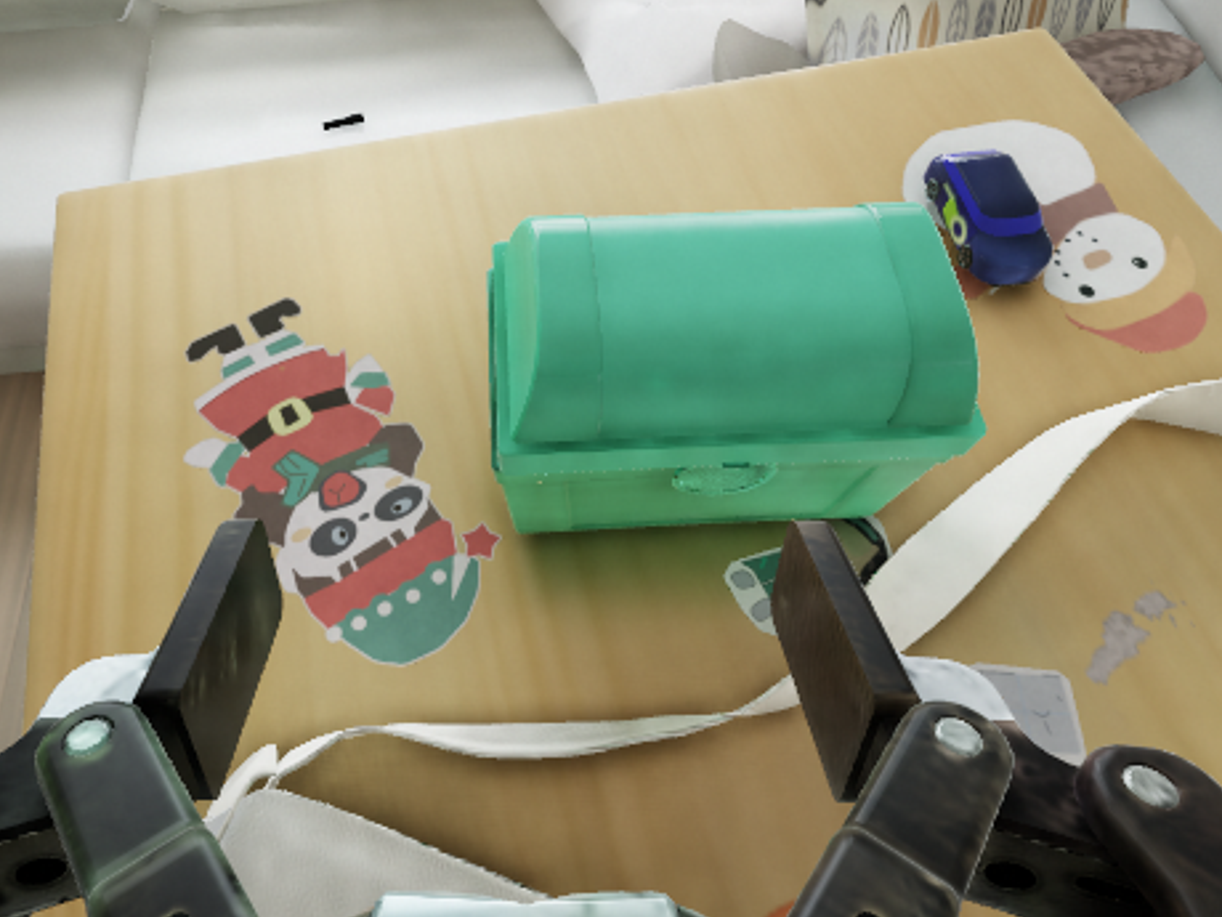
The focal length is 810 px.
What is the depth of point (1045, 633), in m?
0.267
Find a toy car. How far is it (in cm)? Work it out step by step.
Location: (1016, 248)
Edges: (959, 152), (1024, 284)
Size in pixels = √((1024 - 959)² + (284 - 152)²) = 147 px
Physical size ≈ 6.3 cm
Depth = focal length · physical size / size in pixels = 810 · 6.3 / 147 = 34.7 cm
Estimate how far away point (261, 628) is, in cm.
13.0
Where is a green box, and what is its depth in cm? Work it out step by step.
Location: (654, 370)
Edges: (489, 376), (977, 352)
Size in pixels = √((977 - 489)² + (376 - 352)²) = 489 px
Physical size ≈ 12.9 cm
Depth = focal length · physical size / size in pixels = 810 · 12.9 / 489 = 21.4 cm
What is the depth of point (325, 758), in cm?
25.0
